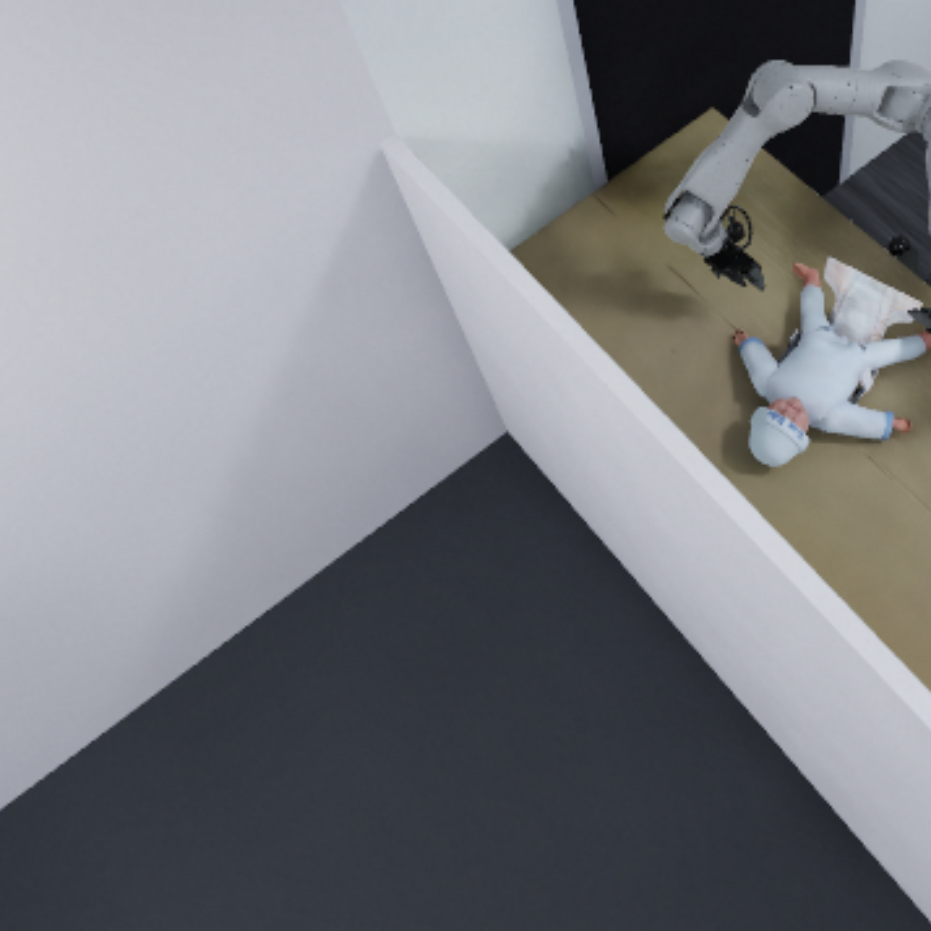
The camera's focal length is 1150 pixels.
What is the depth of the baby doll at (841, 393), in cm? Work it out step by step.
Physical size ≈ 45.5 cm
Endpoints: (733, 336), (910, 430)
Size in pixels = √((910 - 733)² + (430 - 336)²) = 200 px
Distance from the camera = focal length × physical size / size in pixels = 1150 × 45.5 / 200 = 261.6 cm
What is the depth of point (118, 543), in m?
2.706
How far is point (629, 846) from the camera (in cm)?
293.1
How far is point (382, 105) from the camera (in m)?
2.281
